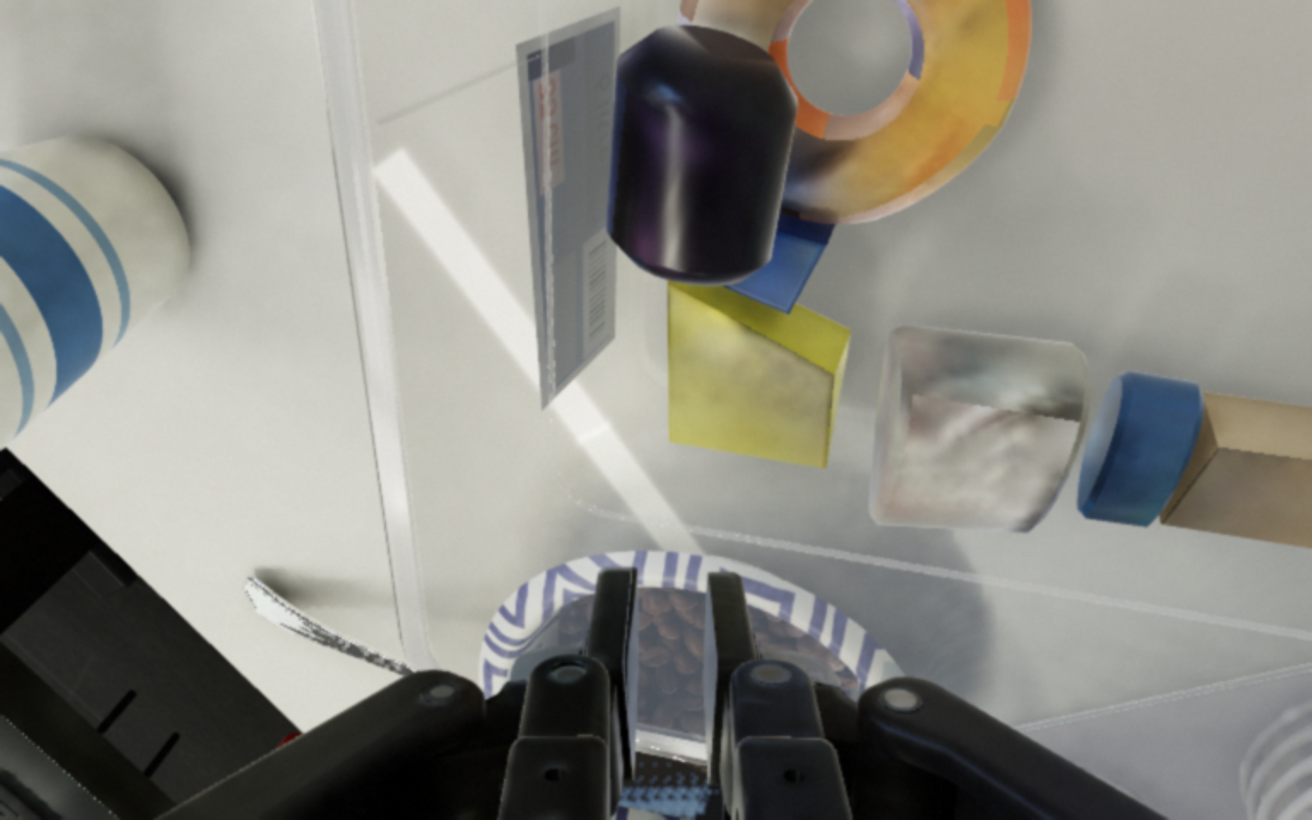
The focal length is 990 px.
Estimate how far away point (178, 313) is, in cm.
33.6
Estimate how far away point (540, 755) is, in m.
0.117
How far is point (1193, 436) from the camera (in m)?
0.243
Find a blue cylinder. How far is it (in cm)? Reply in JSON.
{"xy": [1131, 446], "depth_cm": 24.4}
